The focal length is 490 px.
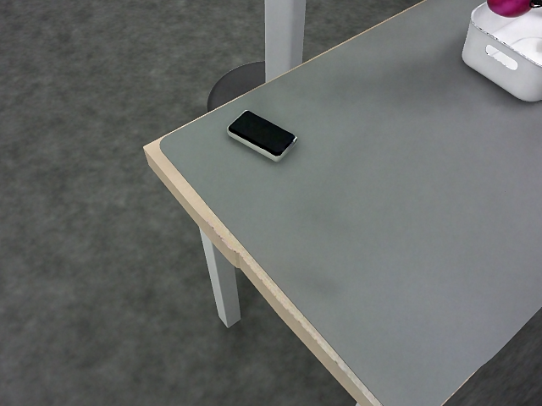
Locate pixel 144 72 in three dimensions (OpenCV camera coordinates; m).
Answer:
(-0.550, -0.568, 2.145)

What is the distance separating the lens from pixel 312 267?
72.4cm

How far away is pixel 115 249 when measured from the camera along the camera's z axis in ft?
5.372

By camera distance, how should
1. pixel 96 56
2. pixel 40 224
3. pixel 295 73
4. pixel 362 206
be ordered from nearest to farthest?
pixel 362 206
pixel 295 73
pixel 40 224
pixel 96 56

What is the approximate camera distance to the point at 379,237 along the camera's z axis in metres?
0.754

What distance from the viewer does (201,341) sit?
1.460m

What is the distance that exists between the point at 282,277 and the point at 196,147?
11.38 inches

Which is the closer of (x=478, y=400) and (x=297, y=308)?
(x=297, y=308)

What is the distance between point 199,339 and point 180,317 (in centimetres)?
9.3

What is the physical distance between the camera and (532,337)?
1.467 metres

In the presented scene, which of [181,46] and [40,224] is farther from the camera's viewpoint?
[181,46]

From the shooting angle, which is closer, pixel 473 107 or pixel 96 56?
pixel 473 107

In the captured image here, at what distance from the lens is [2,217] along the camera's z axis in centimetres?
171.0

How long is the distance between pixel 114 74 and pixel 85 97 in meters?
0.172

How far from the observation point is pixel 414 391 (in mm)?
624

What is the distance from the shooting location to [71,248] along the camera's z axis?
64.61 inches

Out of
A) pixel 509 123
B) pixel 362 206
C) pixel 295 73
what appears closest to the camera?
pixel 362 206

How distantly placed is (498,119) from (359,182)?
303mm

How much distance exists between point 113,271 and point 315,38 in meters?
1.395

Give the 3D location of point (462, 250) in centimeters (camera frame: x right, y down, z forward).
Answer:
(28.7, 7.2, 74.0)

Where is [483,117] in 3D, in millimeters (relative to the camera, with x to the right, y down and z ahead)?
(387, -157, 900)

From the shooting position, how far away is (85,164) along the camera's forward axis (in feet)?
6.061

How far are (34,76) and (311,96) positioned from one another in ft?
5.442
